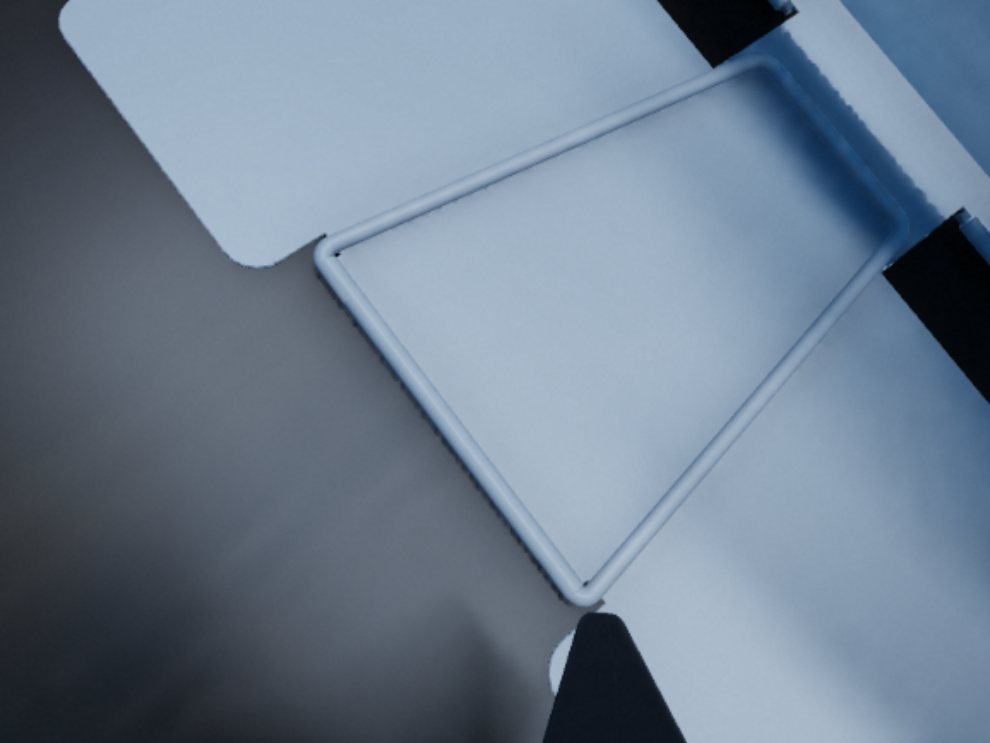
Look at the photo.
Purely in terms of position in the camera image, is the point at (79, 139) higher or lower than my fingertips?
Higher.
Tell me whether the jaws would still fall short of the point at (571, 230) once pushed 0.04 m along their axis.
Yes.
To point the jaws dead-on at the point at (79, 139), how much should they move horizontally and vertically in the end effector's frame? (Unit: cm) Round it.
Left 9 cm and up 3 cm.
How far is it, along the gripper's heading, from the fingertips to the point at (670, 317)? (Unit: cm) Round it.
8 cm.
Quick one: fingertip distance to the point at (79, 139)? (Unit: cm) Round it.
13 cm.
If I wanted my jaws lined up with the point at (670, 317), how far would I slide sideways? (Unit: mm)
Right 17 mm.
